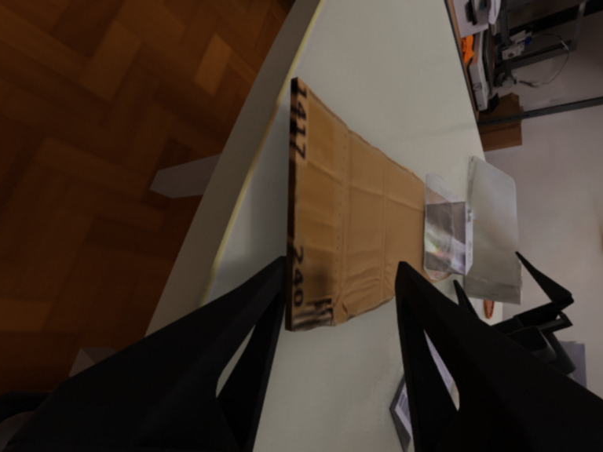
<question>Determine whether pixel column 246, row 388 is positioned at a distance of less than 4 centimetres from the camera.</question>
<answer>No</answer>
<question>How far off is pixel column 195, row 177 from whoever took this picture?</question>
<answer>Approx. 65.4 centimetres</answer>
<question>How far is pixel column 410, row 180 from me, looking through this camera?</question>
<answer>Approx. 23.1 centimetres</answer>
